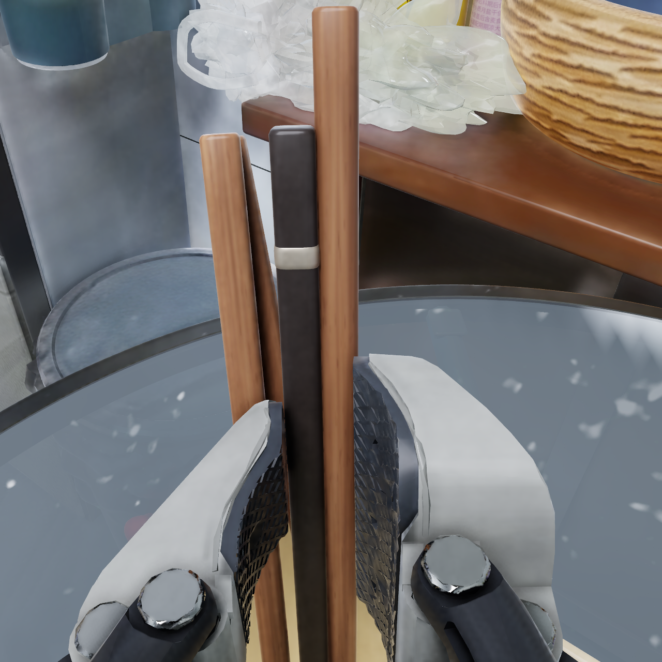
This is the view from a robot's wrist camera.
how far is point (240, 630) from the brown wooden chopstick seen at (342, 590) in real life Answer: ~0.051 m.
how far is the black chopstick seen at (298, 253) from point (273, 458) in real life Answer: ~0.035 m.
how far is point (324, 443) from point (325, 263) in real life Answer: ~0.037 m.
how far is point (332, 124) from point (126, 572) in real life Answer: ~0.074 m.
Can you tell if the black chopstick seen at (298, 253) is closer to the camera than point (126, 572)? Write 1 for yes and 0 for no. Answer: 0
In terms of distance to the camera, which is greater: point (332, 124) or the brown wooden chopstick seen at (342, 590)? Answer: The brown wooden chopstick seen at (342, 590).
